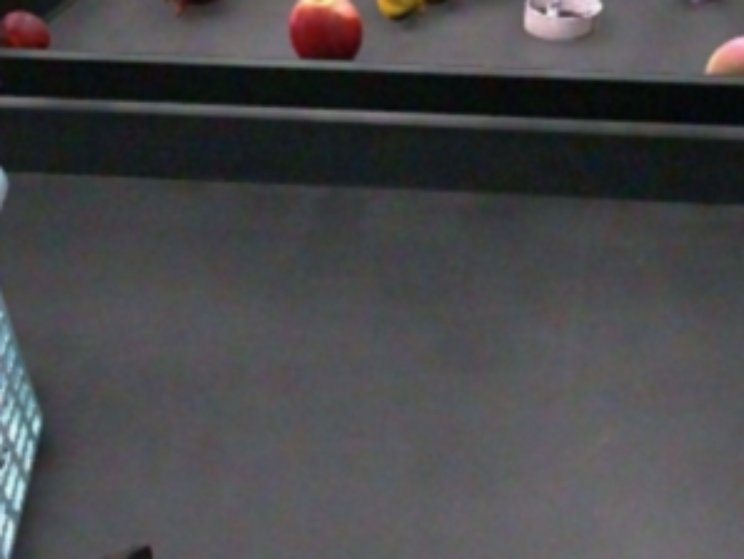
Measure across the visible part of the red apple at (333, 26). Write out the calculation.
Actual size ≈ 7.6 cm
Edges: (290, 26), (361, 26)
Size in the image = 361 - 290 = 71 px
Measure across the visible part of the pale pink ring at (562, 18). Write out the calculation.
Actual size ≈ 9.0 cm
Edges: (524, 16), (599, 16)
Size in the image = 599 - 524 = 75 px
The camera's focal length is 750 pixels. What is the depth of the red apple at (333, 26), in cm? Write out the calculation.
Distance from the camera = focal length * actual size / size in the image = 750 * 7.6 / 71 = 80.3 cm
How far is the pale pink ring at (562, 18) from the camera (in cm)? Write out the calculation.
Distance from the camera = focal length * actual size / size in the image = 750 * 9.0 / 75 = 90.0 cm
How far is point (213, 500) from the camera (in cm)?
49.7
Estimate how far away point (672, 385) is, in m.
0.57
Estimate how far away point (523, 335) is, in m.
0.61
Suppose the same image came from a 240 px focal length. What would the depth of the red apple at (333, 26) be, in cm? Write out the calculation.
Distance from the camera = focal length * actual size / size in the image = 240 * 7.6 / 71 = 25.7 cm
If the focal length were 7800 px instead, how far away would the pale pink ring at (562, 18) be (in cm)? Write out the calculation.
Distance from the camera = focal length * actual size / size in the image = 7800 * 9.0 / 75 = 936.0 cm
